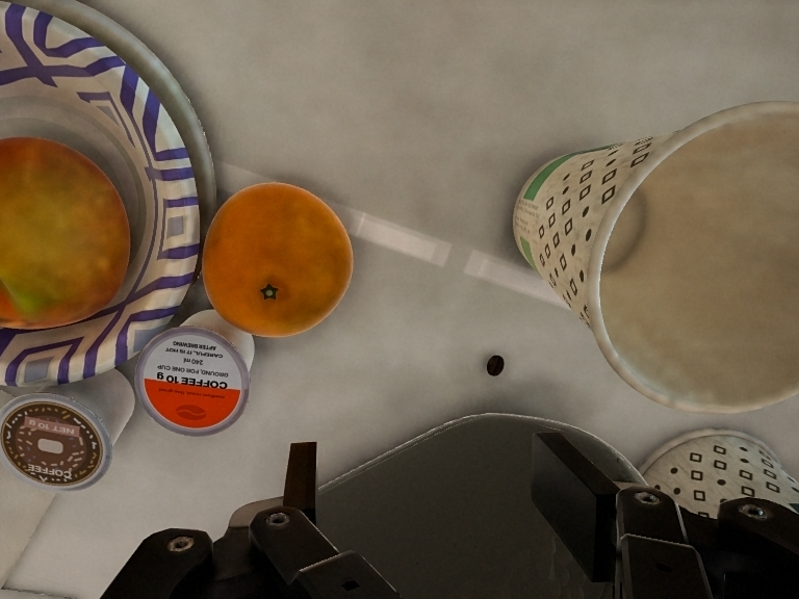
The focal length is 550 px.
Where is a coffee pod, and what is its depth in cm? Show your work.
Position in the image: (59, 434)
Opposite edges: (54, 384), (81, 489)
Apparent size = sqrt((81 - 54)**2 + (489 - 384)**2) = 108 px
Actual size ~ 4.8 cm
Distance = focal length * actual size / apparent size = 550 * 4.8 / 108 = 24.4 cm
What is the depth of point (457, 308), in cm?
27.3
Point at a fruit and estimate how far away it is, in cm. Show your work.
Position in the image: (55, 223)
Opposite edges: (21, 136), (21, 328)
Apparent size = 328 - 136 = 192 px
Actual size ~ 7.5 cm
Distance = focal length * actual size / apparent size = 550 * 7.5 / 192 = 21.5 cm
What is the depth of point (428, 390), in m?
0.285
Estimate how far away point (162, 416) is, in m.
0.235
